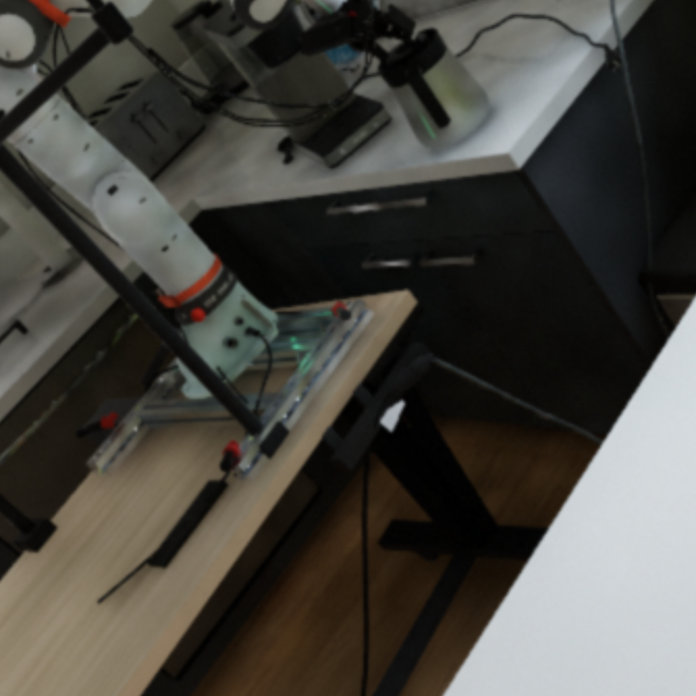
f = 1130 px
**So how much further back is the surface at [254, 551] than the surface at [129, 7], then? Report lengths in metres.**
1.10 m

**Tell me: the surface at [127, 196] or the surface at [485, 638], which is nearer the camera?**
The surface at [485, 638]

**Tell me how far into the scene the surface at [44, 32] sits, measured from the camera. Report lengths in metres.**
1.83 m

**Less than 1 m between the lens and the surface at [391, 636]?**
Nope

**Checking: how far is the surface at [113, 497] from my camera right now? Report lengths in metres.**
2.15 m

